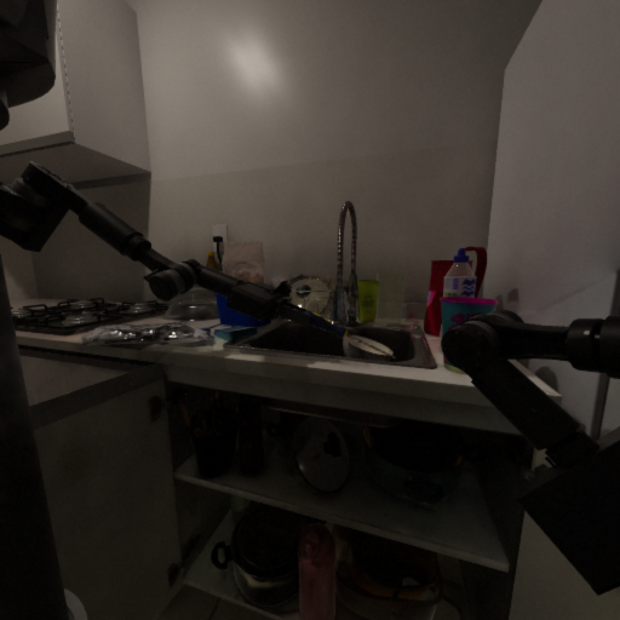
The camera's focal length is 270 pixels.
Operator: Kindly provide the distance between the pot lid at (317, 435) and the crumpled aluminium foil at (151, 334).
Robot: approx. 497 mm
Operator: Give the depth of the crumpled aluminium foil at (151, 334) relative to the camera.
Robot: approx. 687 mm
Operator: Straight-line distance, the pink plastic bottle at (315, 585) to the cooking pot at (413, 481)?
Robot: approx. 353 mm
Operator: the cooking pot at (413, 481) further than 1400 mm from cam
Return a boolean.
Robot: false
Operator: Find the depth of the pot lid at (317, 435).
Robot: approx. 699 mm
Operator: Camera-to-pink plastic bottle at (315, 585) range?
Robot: approx. 629 mm
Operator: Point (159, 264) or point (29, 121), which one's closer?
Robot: point (159, 264)
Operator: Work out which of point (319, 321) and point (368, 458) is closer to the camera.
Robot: point (319, 321)
